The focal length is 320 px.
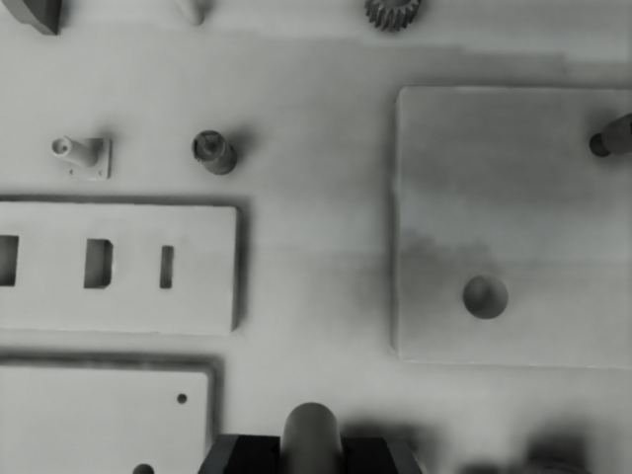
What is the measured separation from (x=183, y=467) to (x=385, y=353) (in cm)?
9.0

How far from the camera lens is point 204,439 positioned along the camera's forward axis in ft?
0.403

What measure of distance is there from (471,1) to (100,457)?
24.2cm

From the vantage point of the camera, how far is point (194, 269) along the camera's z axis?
0.127 m

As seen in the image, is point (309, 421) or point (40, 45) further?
point (40, 45)

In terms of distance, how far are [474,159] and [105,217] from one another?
0.483 feet

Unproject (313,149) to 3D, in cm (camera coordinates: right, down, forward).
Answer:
(-0.1, -3.7, 13.7)

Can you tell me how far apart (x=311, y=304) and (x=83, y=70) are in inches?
5.63

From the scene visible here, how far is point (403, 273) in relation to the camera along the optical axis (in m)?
0.120

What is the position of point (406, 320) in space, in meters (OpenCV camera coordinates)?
(0.034, 0.031, 0.119)

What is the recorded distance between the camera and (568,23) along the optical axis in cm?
13.8

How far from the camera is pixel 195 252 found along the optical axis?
0.127 meters

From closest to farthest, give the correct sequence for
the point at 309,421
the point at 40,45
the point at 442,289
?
the point at 309,421
the point at 442,289
the point at 40,45

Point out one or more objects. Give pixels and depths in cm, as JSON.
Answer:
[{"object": "stepped grey cylinder", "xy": [209, 146], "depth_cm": 11.9}]

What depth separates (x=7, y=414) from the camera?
12.4 cm

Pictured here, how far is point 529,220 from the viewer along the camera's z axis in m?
0.120

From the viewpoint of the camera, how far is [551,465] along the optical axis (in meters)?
0.123

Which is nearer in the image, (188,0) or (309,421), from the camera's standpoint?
(309,421)
